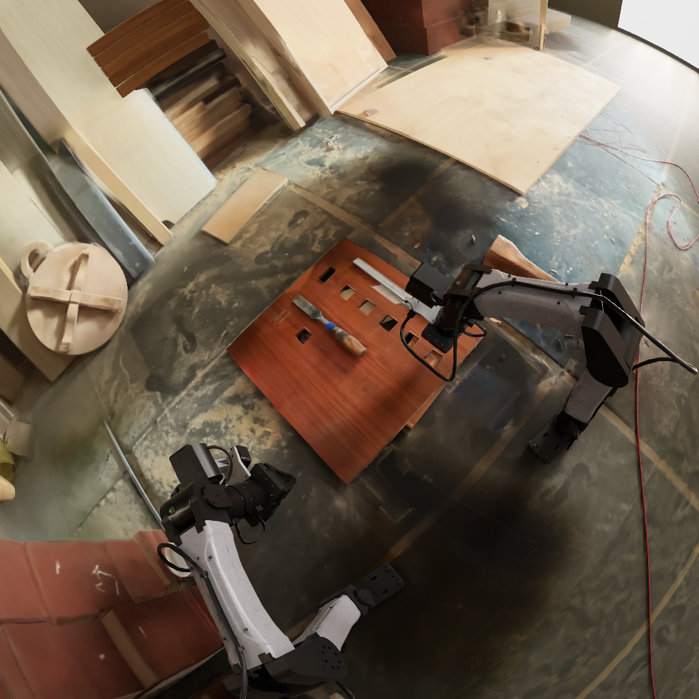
* **pixel [416, 448] or the long narrow strip near [381, 278] in front:** pixel [416, 448]
* **greater camera distance (the brown wooden board near [346, 394], the light wooden plank near [237, 220]):** the light wooden plank
* **farther of pixel [111, 646] and pixel [510, 401]:** pixel [510, 401]
* **pixel [123, 324] camera range:** 108.8 cm
* **measured depth of pixel [678, 321]:** 71.5 cm
